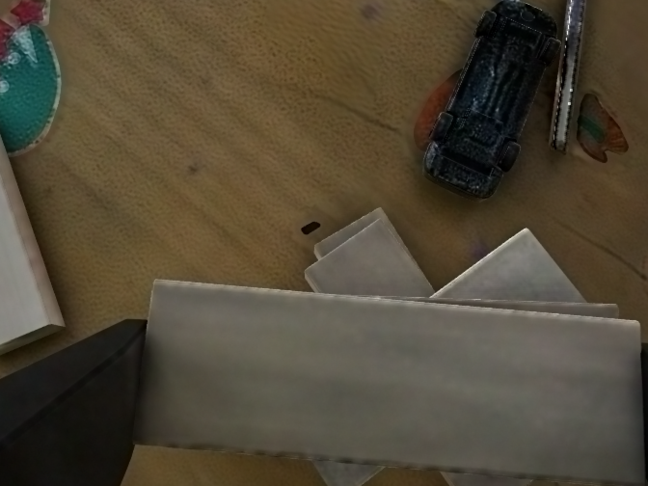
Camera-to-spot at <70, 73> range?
Depth: 9.3 in.
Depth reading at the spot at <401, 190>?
Around 9.1 in.
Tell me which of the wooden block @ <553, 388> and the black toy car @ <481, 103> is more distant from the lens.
The black toy car, I'd say.
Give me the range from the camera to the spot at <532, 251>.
I'd estimate 6.6 in.
